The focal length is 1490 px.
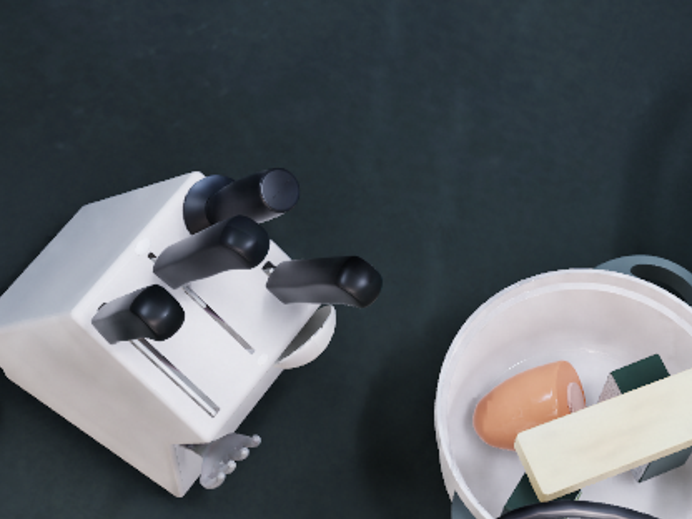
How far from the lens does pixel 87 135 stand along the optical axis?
663mm

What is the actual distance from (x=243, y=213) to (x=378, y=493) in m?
0.171

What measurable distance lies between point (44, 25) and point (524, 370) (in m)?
0.273

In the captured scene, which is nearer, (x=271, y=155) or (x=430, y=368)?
(x=430, y=368)

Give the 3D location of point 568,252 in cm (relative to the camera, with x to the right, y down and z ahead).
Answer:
(9.5, -0.3, 64.1)

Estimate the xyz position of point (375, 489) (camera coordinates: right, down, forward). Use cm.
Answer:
(1.2, 9.1, 59.4)

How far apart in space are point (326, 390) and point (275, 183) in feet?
0.575

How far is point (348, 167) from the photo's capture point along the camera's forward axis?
2.159 feet

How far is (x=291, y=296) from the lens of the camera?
499 millimetres

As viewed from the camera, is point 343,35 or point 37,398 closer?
point 37,398

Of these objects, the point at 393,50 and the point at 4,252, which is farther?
the point at 393,50

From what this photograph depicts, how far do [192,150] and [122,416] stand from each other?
0.161m

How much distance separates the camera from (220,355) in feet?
1.640

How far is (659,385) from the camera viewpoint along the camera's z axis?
1.838ft

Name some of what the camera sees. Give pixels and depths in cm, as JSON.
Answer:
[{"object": "toy kitchen knife", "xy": [225, 247], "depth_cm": 44.9}]

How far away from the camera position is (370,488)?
23.38 inches

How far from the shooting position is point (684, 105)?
2.213 ft

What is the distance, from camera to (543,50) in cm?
68.7
